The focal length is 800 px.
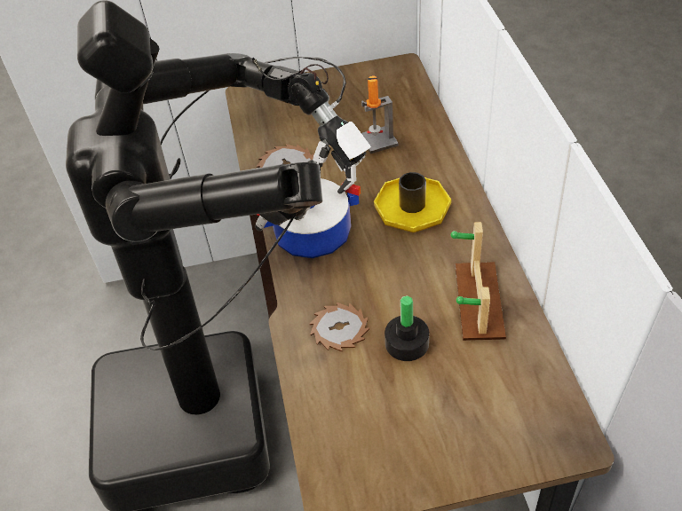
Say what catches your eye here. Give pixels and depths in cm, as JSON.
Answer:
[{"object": "small brown-rimmed blade", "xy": [320, 327], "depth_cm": 174.7}, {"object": "drip tray", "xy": [429, 206], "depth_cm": 197.5}, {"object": "tub", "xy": [290, 239], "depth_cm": 185.9}, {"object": "grey metal stand", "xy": [384, 137], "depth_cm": 215.1}, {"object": "rack", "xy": [483, 309], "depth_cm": 164.0}]

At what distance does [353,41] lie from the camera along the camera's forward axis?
2.35 m

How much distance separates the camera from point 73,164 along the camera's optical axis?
1.56 m

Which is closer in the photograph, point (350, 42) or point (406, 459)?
point (406, 459)

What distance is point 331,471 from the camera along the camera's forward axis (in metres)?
1.52

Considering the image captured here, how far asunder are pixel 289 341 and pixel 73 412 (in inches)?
44.85

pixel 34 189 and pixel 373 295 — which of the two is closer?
pixel 373 295

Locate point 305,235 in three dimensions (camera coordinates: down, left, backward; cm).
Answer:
(-4.6, 8.2, -183.5)

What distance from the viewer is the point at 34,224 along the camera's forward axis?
313.5 cm

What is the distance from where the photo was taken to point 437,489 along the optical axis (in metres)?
1.49

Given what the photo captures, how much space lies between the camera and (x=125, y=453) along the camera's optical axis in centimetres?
218.6

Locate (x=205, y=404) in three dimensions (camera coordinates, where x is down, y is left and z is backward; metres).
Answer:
(0.414, 0.377, -2.236)

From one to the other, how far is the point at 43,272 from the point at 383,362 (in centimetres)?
174.6

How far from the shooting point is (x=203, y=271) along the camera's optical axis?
9.539ft

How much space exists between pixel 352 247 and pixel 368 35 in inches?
30.26

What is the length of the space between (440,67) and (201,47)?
0.67 m

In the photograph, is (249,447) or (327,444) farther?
(249,447)

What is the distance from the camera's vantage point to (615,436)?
1.51 m
